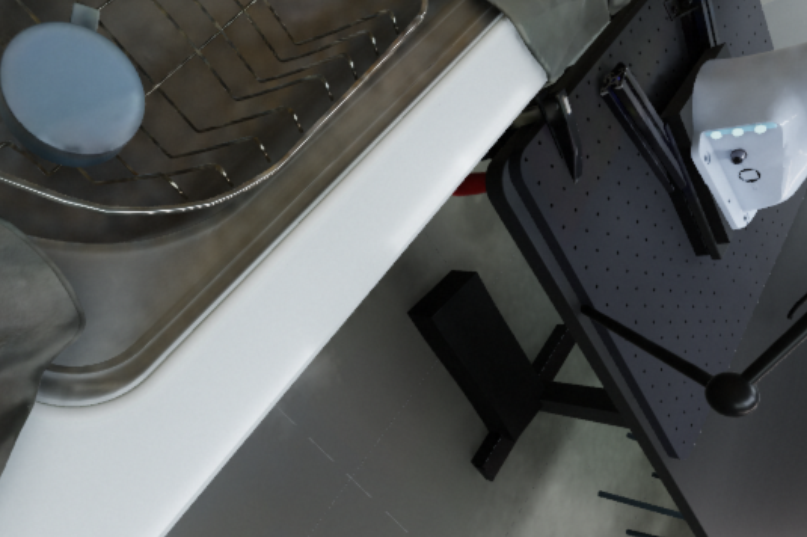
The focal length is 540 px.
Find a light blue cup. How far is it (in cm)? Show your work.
Location: (46, 83)
Edge pixels: (9, 130), (126, 56)
Span in the image = sqrt((126 - 9)^2 + (130 - 56)^2) = 138 px
True span ≈ 7.9 cm
Distance = focal length * true span / span in the image = 540 * 7.9 / 138 = 30.9 cm
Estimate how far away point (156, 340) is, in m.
0.25
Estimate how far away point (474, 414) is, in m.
1.55
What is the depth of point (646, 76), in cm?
68.4
